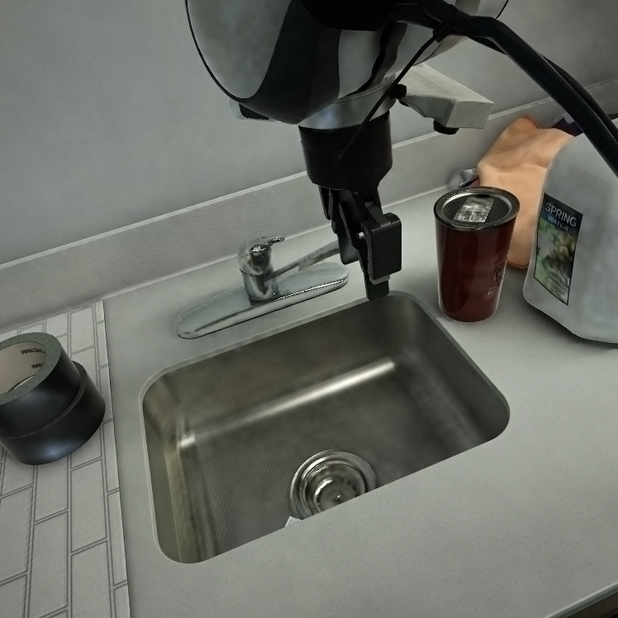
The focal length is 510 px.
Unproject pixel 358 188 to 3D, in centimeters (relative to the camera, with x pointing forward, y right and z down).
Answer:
(41.2, 4.0, -9.7)

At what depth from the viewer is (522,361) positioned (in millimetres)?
572

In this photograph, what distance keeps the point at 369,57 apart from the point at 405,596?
0.393 m

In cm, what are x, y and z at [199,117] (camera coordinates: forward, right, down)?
(69.8, -15.0, -26.2)

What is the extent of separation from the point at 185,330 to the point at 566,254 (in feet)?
1.549

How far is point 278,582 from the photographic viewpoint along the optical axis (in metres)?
0.433

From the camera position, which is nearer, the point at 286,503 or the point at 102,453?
the point at 102,453

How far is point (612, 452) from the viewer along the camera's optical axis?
0.474 meters

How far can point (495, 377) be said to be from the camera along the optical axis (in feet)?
1.840

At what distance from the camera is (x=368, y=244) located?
1.375 ft

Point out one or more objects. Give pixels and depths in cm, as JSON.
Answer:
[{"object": "faucet", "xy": [265, 287], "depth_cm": 68.6}, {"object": "dark red tumbler", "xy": [477, 296], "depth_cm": 59.8}]

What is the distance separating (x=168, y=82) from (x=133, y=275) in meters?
0.290

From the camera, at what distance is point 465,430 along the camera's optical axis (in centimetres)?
67.4

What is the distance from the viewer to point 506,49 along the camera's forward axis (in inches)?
6.72

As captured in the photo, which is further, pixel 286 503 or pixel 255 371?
pixel 255 371

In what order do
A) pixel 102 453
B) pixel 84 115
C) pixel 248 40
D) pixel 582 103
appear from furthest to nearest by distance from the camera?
pixel 84 115
pixel 102 453
pixel 248 40
pixel 582 103

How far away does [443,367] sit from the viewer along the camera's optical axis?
704 mm

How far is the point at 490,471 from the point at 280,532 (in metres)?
0.205
